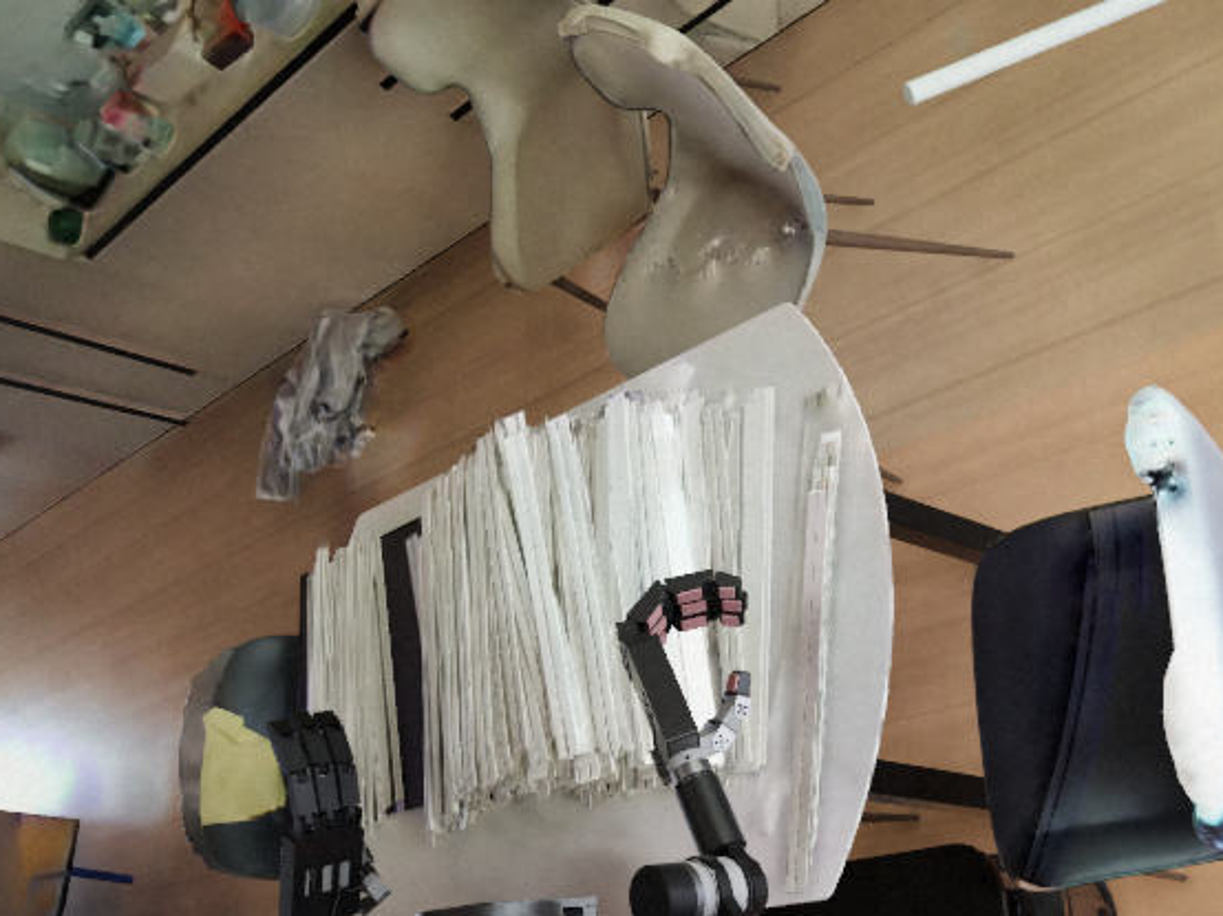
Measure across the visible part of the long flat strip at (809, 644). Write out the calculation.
Real size: about 50.4 cm
Endpoints: (794, 893), (819, 490)
Size in pixels = sqrt((819 - 794)^2 + (893 - 490)^2) = 404 px
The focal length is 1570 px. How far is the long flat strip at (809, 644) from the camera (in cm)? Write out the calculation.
Distance = focal length * real size / size in pixels = 1570 * 50.4 / 404 = 195.9 cm
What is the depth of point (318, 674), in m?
2.813
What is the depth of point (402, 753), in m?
2.612
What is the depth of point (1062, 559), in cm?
207.2
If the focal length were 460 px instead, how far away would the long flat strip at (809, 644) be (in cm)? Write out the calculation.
Distance = focal length * real size / size in pixels = 460 * 50.4 / 404 = 57.4 cm
